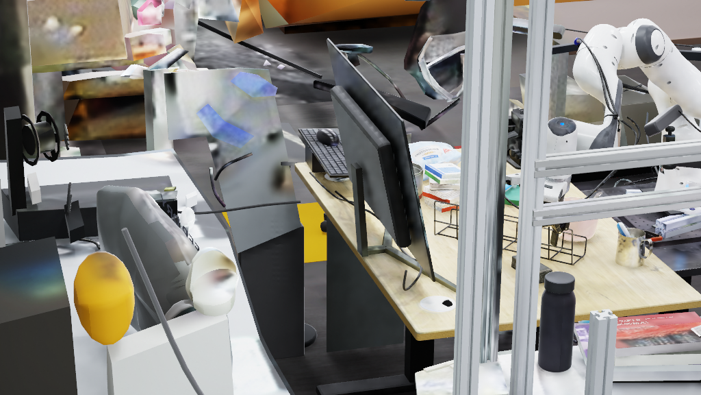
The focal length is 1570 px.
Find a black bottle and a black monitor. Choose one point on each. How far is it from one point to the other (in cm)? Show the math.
Black bottle: at (564, 304), depth ~ 360.0 cm
Black monitor: at (367, 124), depth ~ 394.4 cm
Offset across the image ~ 61.9 cm
Depth offset = 394.4 - 360.0 = 34.4 cm
Distance = sqrt(offset across the image**2 + depth offset**2) = sqrt(61.9**2 + 34.4**2) = 70.8 cm
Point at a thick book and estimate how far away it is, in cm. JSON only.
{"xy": [676, 356], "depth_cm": 352.1}
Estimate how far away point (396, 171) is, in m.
3.844
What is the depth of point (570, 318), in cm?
362.2
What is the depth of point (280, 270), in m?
5.133
